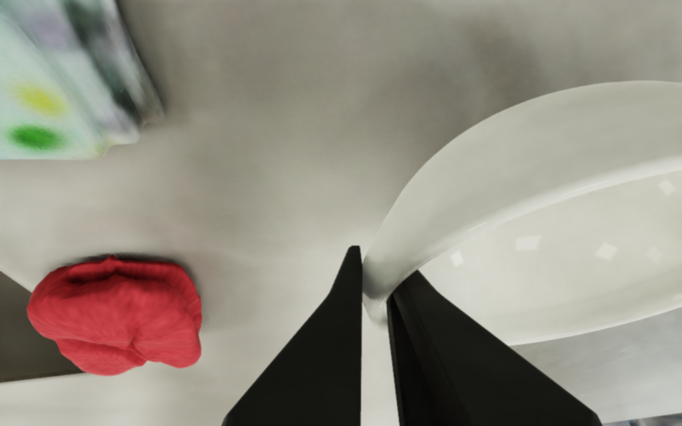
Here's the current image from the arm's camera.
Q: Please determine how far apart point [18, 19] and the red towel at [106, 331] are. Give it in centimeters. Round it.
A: 16
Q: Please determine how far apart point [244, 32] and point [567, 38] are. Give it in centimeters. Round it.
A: 11
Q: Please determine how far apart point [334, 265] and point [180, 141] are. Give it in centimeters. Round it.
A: 12
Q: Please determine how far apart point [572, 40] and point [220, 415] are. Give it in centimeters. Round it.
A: 56
